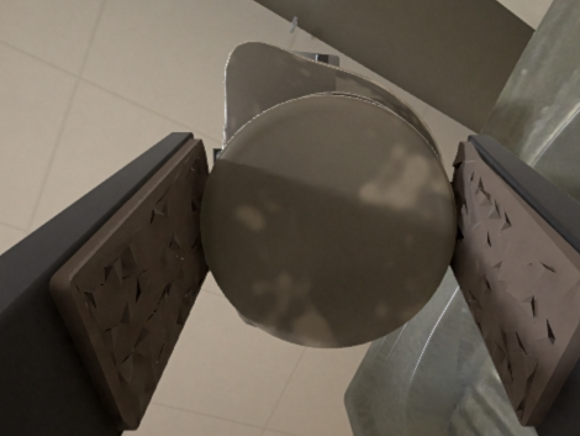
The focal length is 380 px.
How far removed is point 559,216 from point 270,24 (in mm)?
1487

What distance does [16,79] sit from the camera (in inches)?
53.84

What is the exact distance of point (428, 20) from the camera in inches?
31.42

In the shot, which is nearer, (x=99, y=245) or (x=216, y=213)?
(x=99, y=245)

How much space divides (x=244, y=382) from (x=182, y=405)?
28.3 centimetres

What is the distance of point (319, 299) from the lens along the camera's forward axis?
0.074 meters

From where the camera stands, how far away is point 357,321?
0.073 m

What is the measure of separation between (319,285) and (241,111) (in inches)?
3.44

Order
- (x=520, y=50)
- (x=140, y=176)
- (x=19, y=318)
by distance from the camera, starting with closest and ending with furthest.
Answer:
1. (x=19, y=318)
2. (x=140, y=176)
3. (x=520, y=50)

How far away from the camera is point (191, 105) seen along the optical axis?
1.421 m

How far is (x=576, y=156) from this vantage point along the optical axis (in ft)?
1.042

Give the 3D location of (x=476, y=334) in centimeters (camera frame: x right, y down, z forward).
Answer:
(19.0, 11.8, 36.1)

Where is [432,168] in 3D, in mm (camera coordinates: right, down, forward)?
(26, -9, 67)

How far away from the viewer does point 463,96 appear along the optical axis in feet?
3.802

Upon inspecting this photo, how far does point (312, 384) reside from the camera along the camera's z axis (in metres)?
1.754

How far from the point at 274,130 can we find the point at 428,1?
81.3cm

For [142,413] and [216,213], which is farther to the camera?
[216,213]

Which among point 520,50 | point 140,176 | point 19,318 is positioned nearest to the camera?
point 19,318

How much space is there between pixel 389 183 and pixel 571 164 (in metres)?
0.351

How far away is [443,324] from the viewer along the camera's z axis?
0.366 meters

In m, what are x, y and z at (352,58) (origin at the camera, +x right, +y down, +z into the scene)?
(0.238, -0.575, 1.407)

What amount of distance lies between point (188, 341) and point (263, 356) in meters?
0.321
